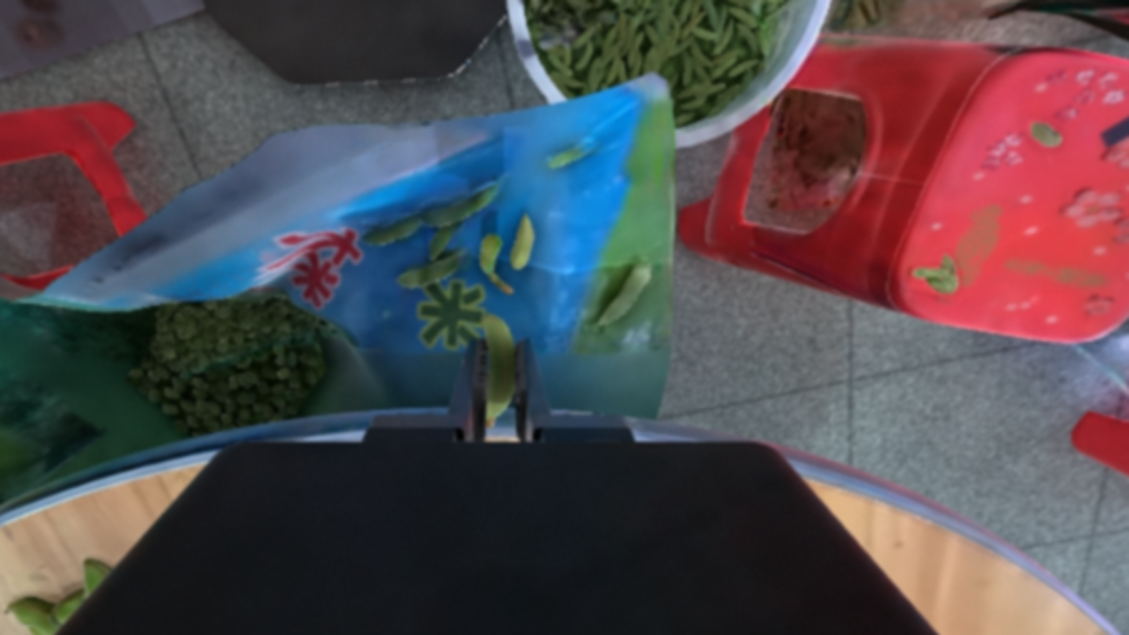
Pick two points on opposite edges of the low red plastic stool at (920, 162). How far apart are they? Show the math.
Physical span ≈ 29.6 cm
Edges: (906, 315), (933, 40)
Apparent span = √((933 − 906)² + (315 − 40)²) = 276 px
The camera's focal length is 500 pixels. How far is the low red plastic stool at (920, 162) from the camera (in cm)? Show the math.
Distance from the camera = focal length × physical span ÷ apparent span = 500 × 29.6 ÷ 276 = 53.6 cm
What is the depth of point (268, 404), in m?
0.474
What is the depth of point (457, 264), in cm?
32.5
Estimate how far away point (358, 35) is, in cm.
80.9
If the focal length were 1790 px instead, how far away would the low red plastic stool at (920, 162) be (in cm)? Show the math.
Distance from the camera = focal length × physical span ÷ apparent span = 1790 × 29.6 ÷ 276 = 192.0 cm
